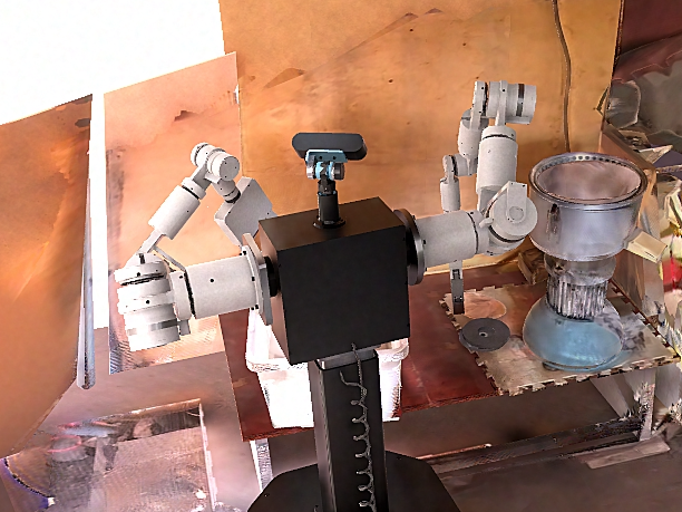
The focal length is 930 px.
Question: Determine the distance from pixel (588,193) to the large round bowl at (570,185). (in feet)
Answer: 0.2

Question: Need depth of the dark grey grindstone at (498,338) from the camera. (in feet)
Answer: 9.5

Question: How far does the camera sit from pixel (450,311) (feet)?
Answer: 10.1

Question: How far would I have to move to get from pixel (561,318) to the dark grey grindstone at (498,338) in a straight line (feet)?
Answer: 0.7

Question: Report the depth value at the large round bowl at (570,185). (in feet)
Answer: 9.0

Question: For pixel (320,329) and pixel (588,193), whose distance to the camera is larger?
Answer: pixel (588,193)

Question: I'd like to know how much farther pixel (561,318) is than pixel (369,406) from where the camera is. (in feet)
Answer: 2.0

